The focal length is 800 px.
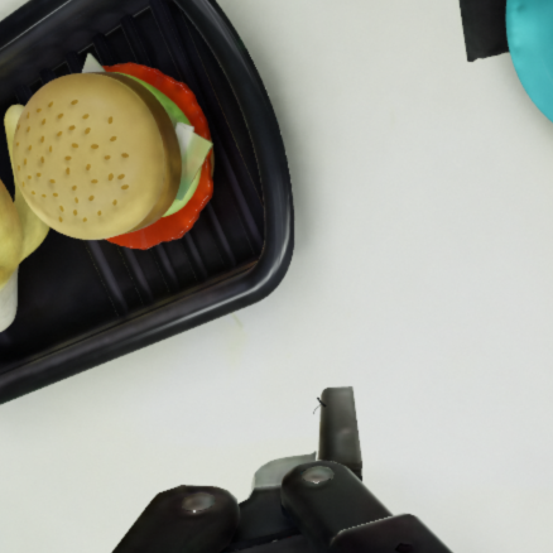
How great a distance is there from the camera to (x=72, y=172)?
0.325 metres

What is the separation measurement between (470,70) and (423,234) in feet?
0.219

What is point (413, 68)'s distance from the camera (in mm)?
326

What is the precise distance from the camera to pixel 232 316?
0.387 m

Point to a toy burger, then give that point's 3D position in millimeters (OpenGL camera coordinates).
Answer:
(135, 169), at (-53, 40, -322)

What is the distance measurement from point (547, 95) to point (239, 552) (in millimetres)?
233

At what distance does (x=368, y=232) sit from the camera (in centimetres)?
34.8

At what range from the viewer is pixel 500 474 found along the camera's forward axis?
0.343m

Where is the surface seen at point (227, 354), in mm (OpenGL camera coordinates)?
(-23, -39, -392)

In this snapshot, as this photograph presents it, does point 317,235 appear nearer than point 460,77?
No

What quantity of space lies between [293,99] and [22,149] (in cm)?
11.2

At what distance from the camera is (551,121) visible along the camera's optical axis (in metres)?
0.307

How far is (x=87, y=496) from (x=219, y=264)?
16.9 centimetres

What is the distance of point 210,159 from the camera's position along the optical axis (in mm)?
355

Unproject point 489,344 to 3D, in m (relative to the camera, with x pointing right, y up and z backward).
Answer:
(0.091, -0.029, -0.334)

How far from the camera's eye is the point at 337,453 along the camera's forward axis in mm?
135
